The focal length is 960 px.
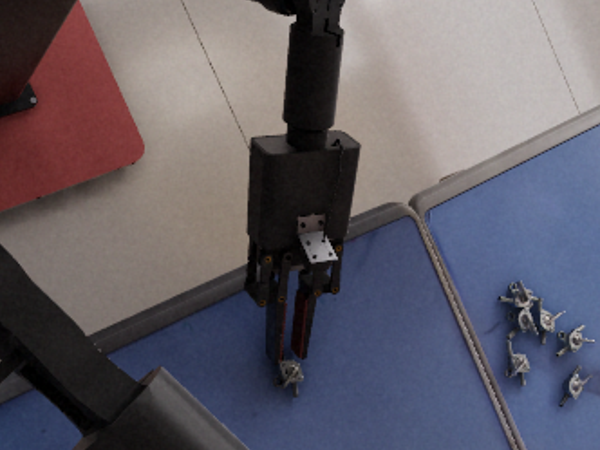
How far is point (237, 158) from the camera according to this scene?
71.40 inches

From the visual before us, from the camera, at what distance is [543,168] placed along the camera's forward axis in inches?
46.34

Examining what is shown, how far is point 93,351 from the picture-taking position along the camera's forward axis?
0.534 m

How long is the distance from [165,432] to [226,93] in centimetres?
135.4

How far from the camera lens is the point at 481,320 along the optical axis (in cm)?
110.3

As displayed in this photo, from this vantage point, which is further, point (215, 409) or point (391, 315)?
point (391, 315)

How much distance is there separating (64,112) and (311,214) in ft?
2.887

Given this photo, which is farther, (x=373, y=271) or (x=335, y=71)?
(x=373, y=271)

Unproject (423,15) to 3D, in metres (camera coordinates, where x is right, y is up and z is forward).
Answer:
(0.262, 0.444, 2.039)

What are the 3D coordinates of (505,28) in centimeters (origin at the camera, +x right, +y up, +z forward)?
(45.6, 43.9, 212.6)

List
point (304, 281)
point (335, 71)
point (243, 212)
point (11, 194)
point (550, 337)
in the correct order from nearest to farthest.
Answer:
point (335, 71) → point (304, 281) → point (550, 337) → point (11, 194) → point (243, 212)

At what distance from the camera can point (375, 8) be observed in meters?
1.990

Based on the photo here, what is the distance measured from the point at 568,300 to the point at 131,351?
54.3 cm

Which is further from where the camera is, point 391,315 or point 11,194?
point 11,194

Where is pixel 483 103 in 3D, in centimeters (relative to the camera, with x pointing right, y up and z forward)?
(39.7, 26.3, 206.9)

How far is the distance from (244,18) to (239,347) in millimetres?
1030

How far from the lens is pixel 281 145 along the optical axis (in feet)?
2.838

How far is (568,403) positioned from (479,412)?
13.6 cm

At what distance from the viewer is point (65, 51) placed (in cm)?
167.3

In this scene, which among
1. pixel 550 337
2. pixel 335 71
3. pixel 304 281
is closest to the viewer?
pixel 335 71

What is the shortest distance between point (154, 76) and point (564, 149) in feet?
2.763

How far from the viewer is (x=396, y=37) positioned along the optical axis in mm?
2002

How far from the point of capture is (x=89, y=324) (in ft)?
5.435
